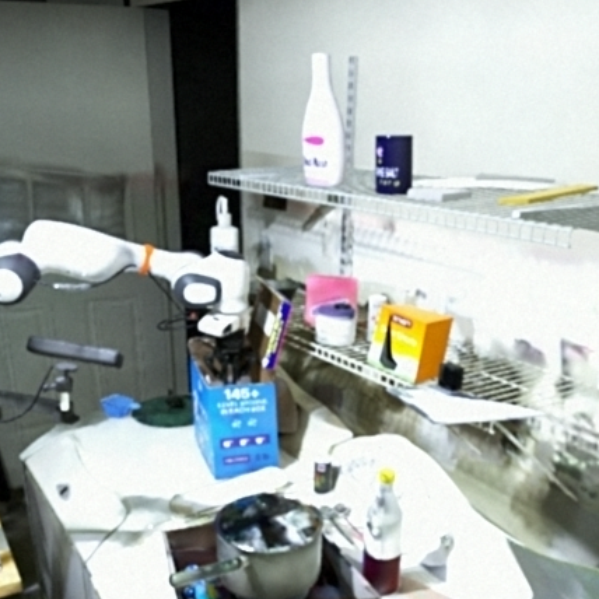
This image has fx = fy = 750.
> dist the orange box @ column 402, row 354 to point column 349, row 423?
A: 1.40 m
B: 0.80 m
B
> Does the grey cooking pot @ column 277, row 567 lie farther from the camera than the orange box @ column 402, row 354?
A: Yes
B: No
B
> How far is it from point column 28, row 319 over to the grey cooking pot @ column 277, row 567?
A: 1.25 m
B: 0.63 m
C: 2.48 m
C
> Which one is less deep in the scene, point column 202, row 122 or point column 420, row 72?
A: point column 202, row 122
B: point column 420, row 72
B
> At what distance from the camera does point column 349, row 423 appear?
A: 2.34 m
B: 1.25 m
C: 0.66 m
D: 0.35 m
A
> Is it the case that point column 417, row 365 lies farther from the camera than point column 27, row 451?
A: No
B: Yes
A
